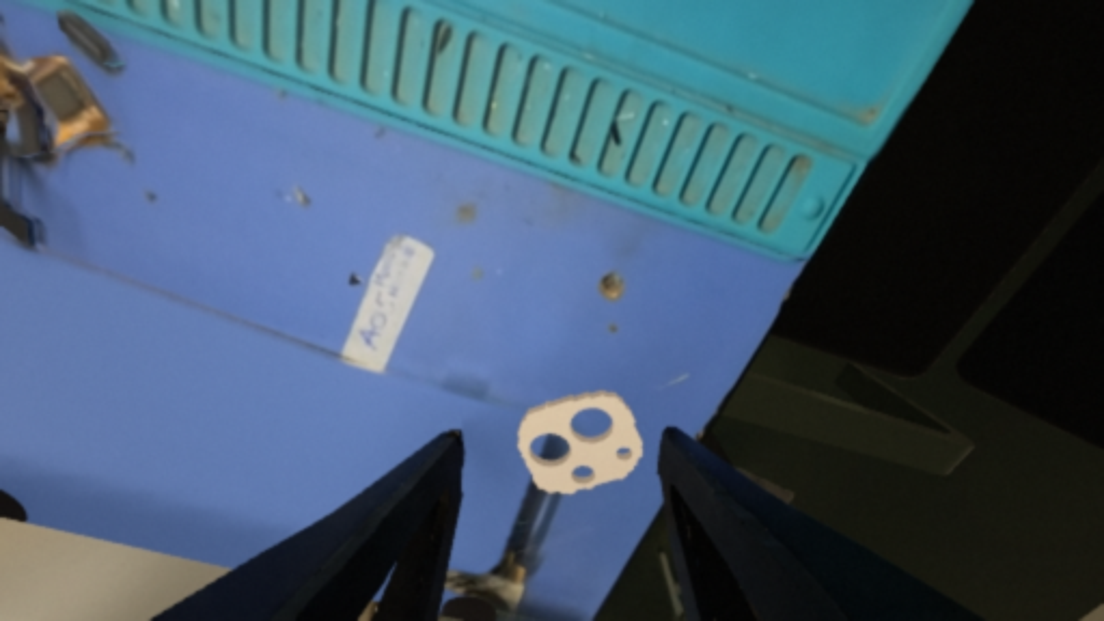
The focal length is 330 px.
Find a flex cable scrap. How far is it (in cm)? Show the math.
Pixel: (87, 111)
Opposite edges: (43, 105), (103, 86)
Apparent size = √((103 − 43)² + (105 − 86)²) = 63 px
Physical size ≈ 1.4 cm
Depth = focal length × physical size / apparent size = 330 × 1.4 / 63 = 7.3 cm
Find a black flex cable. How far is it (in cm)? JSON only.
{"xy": [22, 126], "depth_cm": 7.2}
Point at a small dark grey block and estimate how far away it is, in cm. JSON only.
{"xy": [89, 31], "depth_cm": 6.6}
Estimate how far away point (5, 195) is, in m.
0.077
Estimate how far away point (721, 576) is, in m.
0.068
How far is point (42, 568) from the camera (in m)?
0.087
